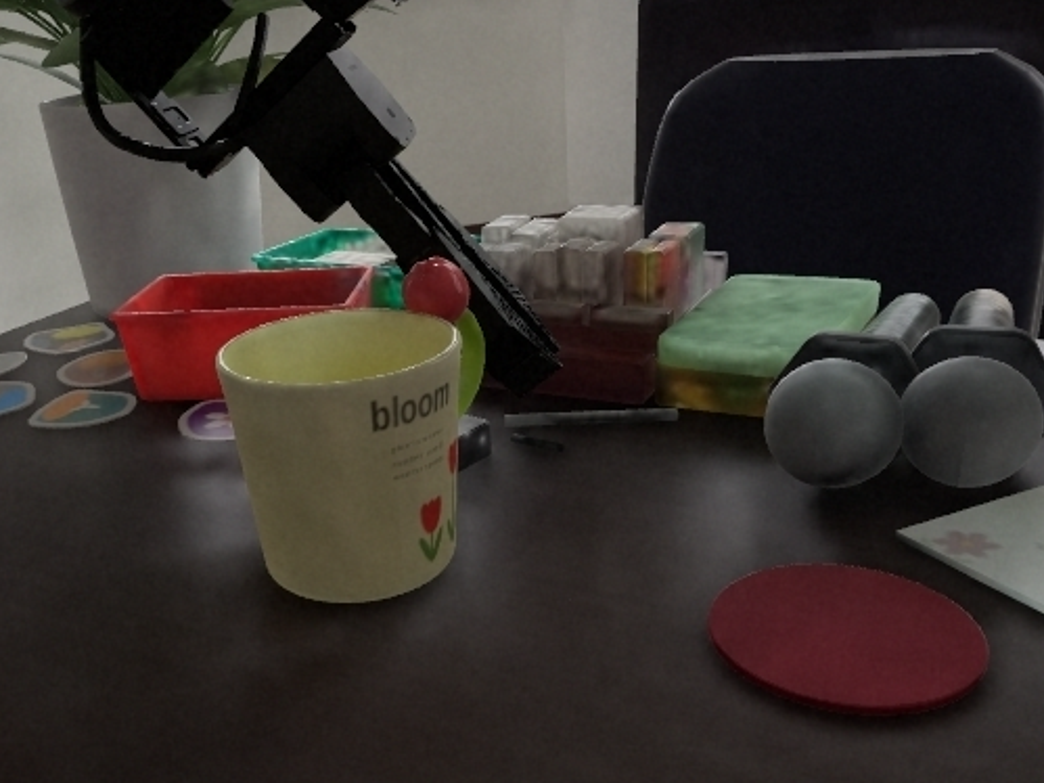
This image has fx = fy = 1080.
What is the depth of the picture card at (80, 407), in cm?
67.0
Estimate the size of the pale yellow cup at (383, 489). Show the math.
Real size: about 12.5 cm
Endpoints: (339, 310), (409, 590)
Size in the image = sqrt((409 - 339)^2 + (590 - 310)^2) = 289 px
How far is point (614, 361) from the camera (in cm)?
58.5
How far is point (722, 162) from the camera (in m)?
1.04
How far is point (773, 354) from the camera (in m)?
0.54
